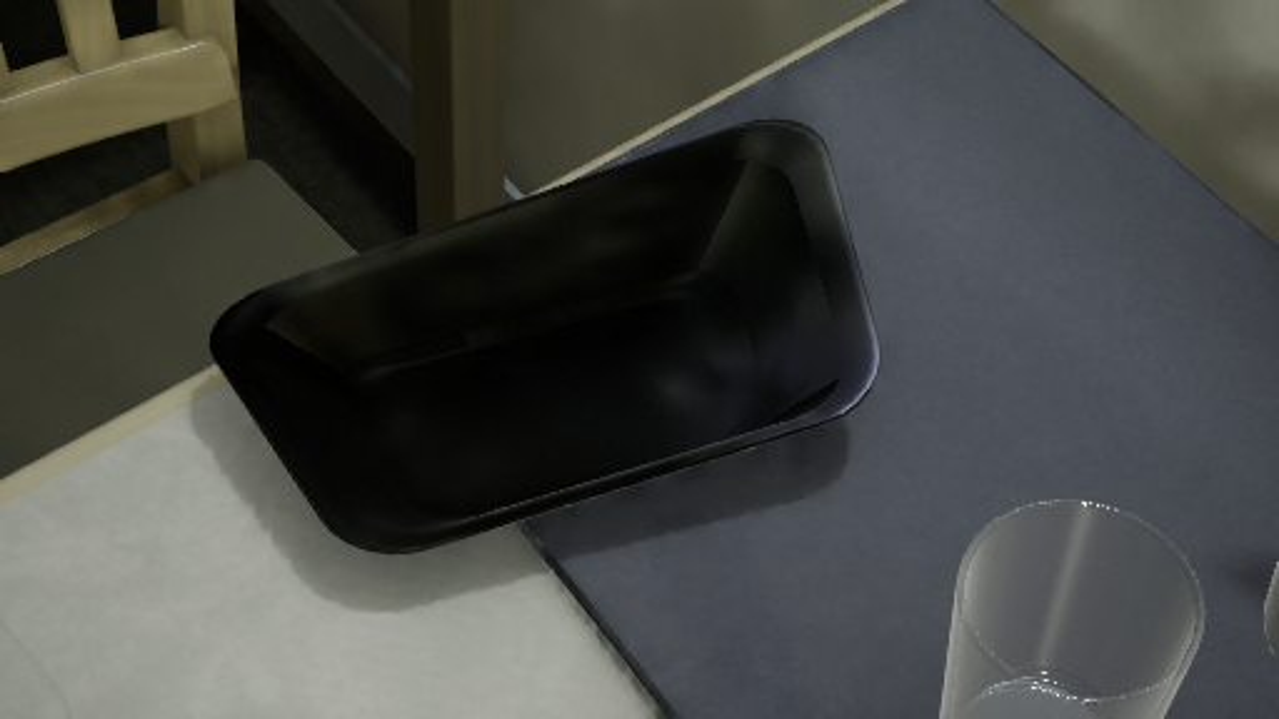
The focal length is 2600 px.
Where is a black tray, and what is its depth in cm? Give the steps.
Pixel: (710, 348)
Edges: (272, 449), (853, 249)
Apparent size = √((853 - 272)² + (449 - 249)²) = 614 px
True size ≈ 22.1 cm
Depth = focal length · true size / apparent size = 2600 · 22.1 / 614 = 93.6 cm
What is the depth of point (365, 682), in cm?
88.5
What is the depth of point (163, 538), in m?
0.92
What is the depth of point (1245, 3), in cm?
119.6
